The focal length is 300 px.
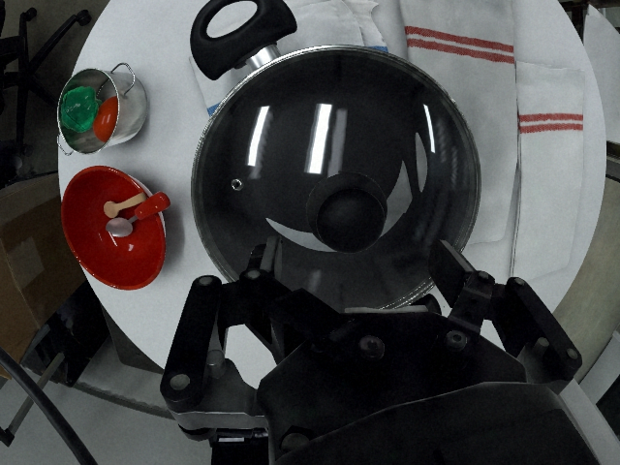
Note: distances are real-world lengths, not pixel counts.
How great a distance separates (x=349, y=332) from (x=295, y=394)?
0.02 meters

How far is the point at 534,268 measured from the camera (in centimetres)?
37.9

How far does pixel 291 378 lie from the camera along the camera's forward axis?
7.1 centimetres

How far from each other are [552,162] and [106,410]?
4.462 feet

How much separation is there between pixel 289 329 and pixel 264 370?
1.382 feet

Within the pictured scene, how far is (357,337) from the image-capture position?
0.07m

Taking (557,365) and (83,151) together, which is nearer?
(557,365)

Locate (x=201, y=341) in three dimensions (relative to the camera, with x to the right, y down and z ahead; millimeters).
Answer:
(-32, 32, 79)

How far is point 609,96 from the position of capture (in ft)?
1.74

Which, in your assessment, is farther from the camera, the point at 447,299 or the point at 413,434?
the point at 447,299

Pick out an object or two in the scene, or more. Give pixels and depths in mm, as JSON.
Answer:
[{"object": "desk chair", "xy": [13, 79], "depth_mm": 619}, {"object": "red handled utensil", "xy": [160, 202], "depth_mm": 242}, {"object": "small wooden spoon", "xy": [110, 209], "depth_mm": 326}, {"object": "white towel", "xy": [542, 252], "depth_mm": 367}, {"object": "black pot", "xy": [272, 26], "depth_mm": 176}, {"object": "green toy vegetable", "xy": [84, 104], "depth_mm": 221}]

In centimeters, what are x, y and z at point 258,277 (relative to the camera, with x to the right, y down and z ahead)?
(-2.0, 1.7, 11.1)

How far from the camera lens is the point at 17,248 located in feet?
1.17

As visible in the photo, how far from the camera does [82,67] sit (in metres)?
0.26

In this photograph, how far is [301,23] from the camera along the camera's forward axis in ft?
0.83

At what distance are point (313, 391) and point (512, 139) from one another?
0.38 metres

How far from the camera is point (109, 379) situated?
0.87 metres

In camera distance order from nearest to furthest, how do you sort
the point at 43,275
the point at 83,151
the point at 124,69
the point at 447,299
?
the point at 447,299 < the point at 83,151 < the point at 124,69 < the point at 43,275
